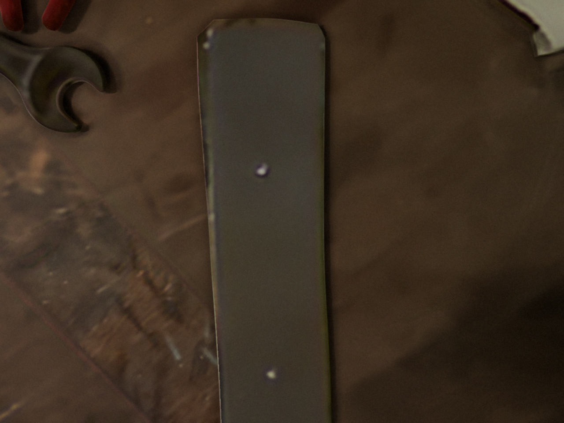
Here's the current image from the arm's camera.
Prompt: If I'm looking through this camera, how far away is the dark double wrench @ (39, 92)? [cm]
Response: The dark double wrench @ (39, 92) has a depth from the camera of 21.9 centimetres.

Prompt: What distance separates the red handled pliers @ (49, 20) from the camera? [cm]
Response: The camera depth at the red handled pliers @ (49, 20) is 21.4 centimetres.

Prompt: How far into the scene is the grey flat bar @ (250, 175), counting from the camera? [cm]
Response: In camera coordinates, the grey flat bar @ (250, 175) has a depth of 22.3 centimetres.

Prompt: I'd like the distance from the camera to pixel (224, 287). [cm]
Response: Pixel (224, 287) appears at a camera distance of 22.5 centimetres.

Prompt: Work out how far pixel (253, 208) is from the camera's viewpoint. [cm]
Response: The distance from the camera to pixel (253, 208) is 22.3 centimetres.

Prompt: camera to pixel (271, 231) distance pls
[cm]
Response: The depth of pixel (271, 231) is 22.4 centimetres.

Prompt: For this image, determine the depth of pixel (10, 51). [cm]
Response: Relative to the camera, pixel (10, 51) sits at a depth of 21.8 centimetres.

